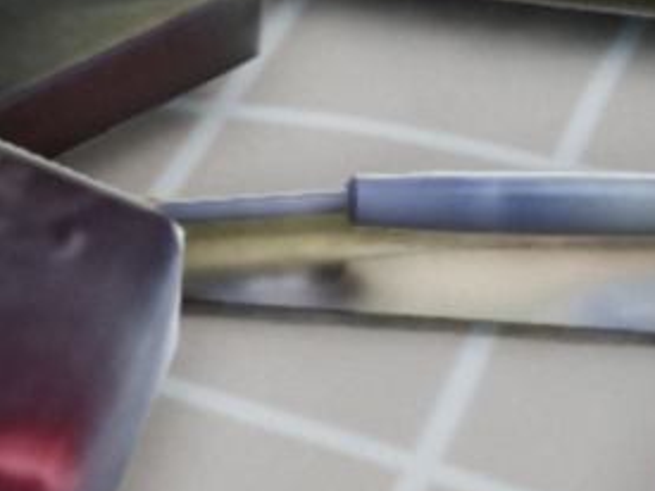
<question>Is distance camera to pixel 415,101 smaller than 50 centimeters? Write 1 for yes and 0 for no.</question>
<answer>1</answer>
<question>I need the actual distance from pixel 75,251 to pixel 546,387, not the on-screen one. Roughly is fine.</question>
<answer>Close to 5 centimeters.</answer>
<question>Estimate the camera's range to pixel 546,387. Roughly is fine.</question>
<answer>Roughly 22 centimeters from the viewpoint.</answer>
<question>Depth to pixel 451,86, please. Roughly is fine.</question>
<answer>Depth: 26 centimeters.</answer>
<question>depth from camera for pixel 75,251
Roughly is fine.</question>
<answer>It's roughly 20 centimeters from the lens.</answer>
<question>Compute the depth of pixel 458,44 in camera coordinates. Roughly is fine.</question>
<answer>27 centimeters from the camera.</answer>
